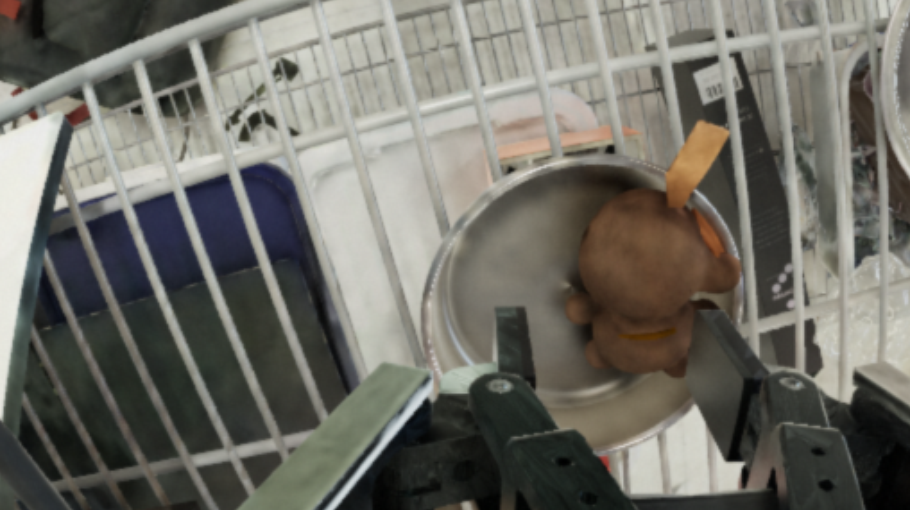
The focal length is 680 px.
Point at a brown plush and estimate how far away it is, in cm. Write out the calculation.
Pixel: (624, 265)
Opposite edges: (596, 212), (732, 289)
Size in pixels = √((732 - 596)² + (289 - 212)²) = 156 px
Physical size ≈ 4.6 cm
Distance from the camera = focal length × physical size / size in pixels = 680 × 4.6 / 156 = 20.1 cm
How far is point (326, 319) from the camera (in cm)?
63.9
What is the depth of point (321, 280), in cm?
61.5
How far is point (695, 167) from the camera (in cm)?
17.5
